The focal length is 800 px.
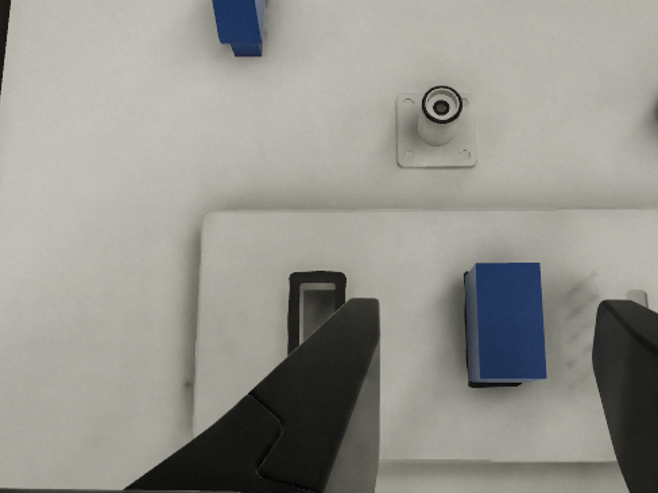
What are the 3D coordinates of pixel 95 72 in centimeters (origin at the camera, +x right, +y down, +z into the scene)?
(-5.5, -4.1, 18.8)

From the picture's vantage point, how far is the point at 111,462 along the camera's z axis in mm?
170

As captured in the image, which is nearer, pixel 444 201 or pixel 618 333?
pixel 618 333

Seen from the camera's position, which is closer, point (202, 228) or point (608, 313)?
point (608, 313)

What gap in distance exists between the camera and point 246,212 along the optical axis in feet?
0.559

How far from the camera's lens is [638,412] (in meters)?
0.095

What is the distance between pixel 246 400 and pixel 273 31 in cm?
12.8

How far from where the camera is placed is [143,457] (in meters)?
0.170

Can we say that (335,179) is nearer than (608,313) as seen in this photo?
No

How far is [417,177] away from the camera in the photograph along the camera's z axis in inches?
7.04

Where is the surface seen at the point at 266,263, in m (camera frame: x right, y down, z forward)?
(-0.013, 0.003, 0.168)

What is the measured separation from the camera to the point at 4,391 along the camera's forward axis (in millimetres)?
174

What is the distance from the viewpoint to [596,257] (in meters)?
0.164

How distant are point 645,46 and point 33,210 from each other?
5.68 inches

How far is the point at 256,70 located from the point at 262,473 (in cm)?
13.5

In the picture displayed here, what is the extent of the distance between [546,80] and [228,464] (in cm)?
14.1

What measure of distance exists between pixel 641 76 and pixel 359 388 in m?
0.132

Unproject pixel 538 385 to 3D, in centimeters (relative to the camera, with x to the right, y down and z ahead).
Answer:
(4.1, 2.8, 16.0)

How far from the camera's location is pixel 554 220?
16.6 cm

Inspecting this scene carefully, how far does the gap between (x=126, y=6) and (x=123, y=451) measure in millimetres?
103

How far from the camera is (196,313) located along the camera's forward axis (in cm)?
17.5
